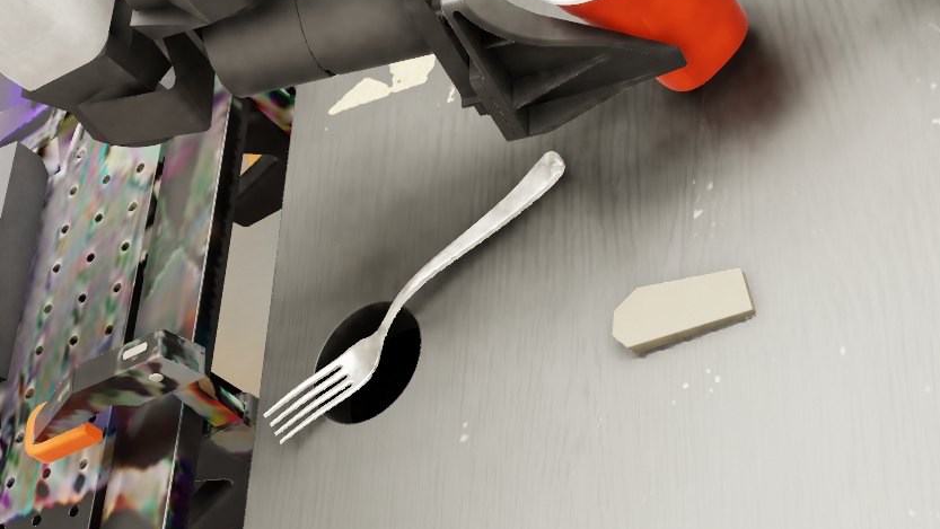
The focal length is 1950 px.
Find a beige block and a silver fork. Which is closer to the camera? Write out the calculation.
Beige block: pixel (650, 313), depth ≈ 84.2 cm
Silver fork: pixel (368, 361), depth ≈ 93.1 cm
Depths: 84.2 < 93.1
Closer: beige block
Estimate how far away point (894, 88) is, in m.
0.841
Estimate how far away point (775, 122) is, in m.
0.868
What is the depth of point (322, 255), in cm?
98.5
